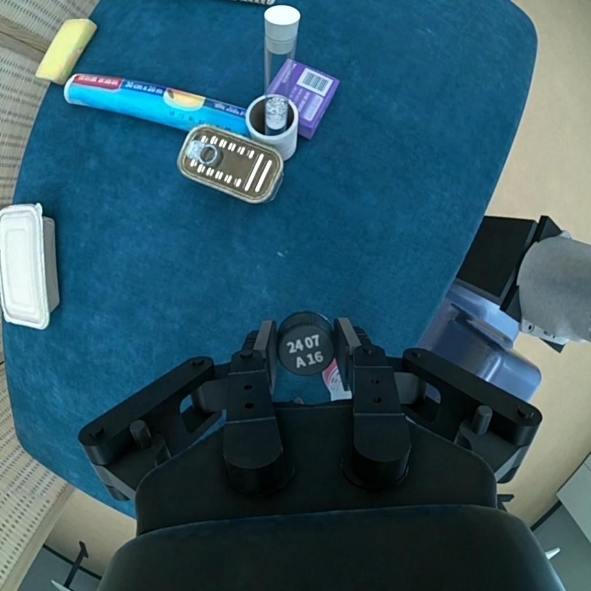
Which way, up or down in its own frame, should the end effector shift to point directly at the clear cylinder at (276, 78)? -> In gripper coordinates, pointing straight at the clear cylinder at (276, 78) requires the gripper to move up.
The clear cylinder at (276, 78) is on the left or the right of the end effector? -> With the gripper as reference, the clear cylinder at (276, 78) sits to the left.
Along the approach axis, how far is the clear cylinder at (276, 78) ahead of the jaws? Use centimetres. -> Projected onto the approach axis, the distance from the fingertips to the clear cylinder at (276, 78) comes to 6.7 cm.
